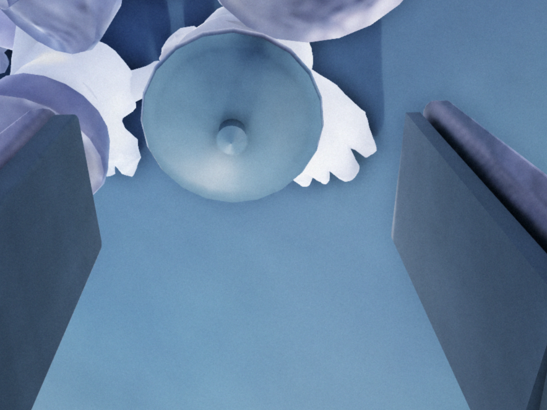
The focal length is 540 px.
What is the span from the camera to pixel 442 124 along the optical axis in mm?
69

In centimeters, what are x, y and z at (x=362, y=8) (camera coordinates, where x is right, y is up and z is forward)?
(1.1, 2.5, 7.0)

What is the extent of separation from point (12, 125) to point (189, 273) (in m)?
0.099

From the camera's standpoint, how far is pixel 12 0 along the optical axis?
0.084m

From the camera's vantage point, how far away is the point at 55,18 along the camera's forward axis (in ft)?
0.287

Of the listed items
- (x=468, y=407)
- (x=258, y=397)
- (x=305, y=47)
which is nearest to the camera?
(x=305, y=47)

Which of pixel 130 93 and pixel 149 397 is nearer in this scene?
pixel 130 93

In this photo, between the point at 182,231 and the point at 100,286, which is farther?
the point at 100,286

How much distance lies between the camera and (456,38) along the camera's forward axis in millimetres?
105

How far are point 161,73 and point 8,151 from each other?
0.092 ft

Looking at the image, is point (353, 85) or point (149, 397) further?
point (149, 397)

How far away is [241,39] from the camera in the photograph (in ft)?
0.259

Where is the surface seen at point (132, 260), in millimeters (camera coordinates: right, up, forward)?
(-44, -17, 167)

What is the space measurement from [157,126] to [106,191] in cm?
7.9

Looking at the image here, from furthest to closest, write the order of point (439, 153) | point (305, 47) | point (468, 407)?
point (468, 407)
point (305, 47)
point (439, 153)

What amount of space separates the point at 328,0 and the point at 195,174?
3.6 centimetres

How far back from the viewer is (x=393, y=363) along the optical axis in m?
0.149

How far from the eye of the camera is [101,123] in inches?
4.18

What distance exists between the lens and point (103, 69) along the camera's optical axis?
114mm

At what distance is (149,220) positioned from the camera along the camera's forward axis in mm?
157

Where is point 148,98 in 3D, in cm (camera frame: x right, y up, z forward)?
(-1.9, 1.6, 8.3)

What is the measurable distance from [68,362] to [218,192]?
151mm

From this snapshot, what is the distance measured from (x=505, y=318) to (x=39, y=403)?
0.770 feet
